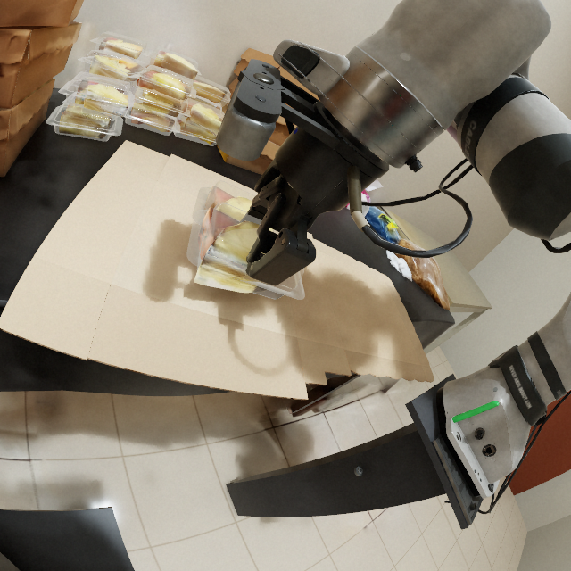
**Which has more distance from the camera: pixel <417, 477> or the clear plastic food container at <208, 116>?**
clear plastic food container at <208, 116>

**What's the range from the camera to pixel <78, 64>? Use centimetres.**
38.7

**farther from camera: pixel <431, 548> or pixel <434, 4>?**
pixel <431, 548>

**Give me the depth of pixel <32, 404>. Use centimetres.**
61.8

